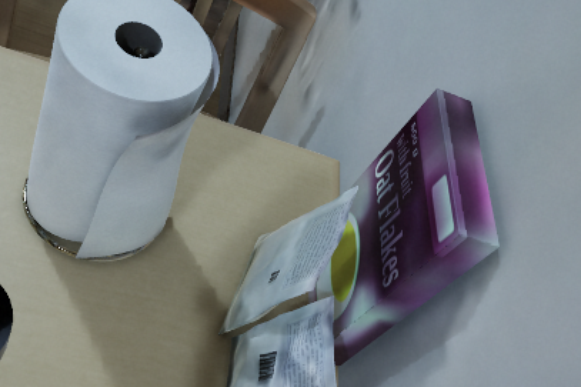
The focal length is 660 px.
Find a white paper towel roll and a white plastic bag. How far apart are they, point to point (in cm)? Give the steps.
White paper towel roll: pixel (160, 77), depth ≈ 57.9 cm
White plastic bag: pixel (303, 350), depth ≈ 68.0 cm
Gap in the image plane ≈ 28.8 cm
Depth gap = 68.0 - 57.9 = 10.1 cm
Straight-line distance = √(gap in the image plane² + depth gap²) = √(28.8² + 10.1²) = 30.5 cm
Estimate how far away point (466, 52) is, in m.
0.77
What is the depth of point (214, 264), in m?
0.84
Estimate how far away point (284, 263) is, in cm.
75.2
